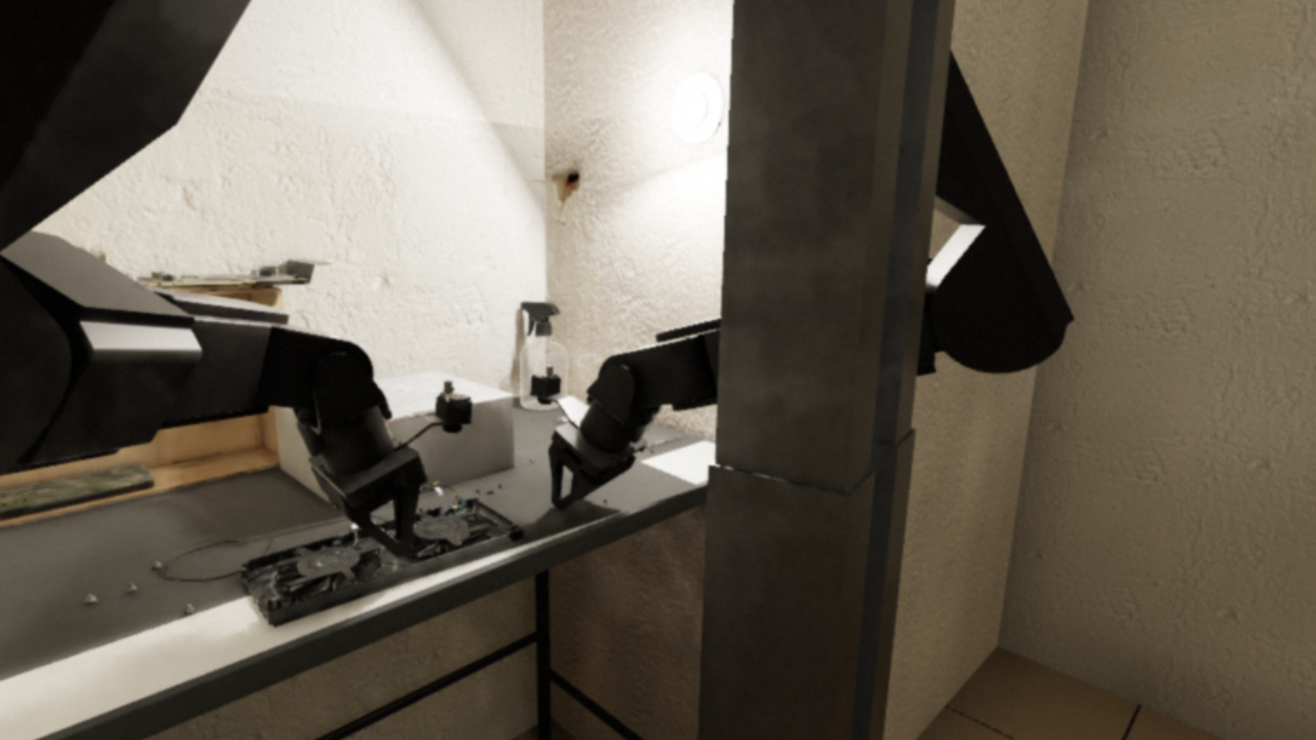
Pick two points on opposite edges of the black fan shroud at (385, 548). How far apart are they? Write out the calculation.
True size ≈ 24.6 cm
Edge pixels: (250, 594), (496, 511)
Size in the image = √((496 − 250)² + (594 − 511)²) = 260 px
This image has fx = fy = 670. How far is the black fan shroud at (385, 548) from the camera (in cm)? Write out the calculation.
Depth = focal length × true size ÷ size in the image = 670 × 24.6 ÷ 260 = 63.4 cm
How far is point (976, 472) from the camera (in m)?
1.39
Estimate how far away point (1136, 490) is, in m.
1.45
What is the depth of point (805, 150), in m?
0.31
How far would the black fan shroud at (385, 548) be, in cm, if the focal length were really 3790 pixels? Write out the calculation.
Depth = focal length × true size ÷ size in the image = 3790 × 24.6 ÷ 260 = 358.6 cm
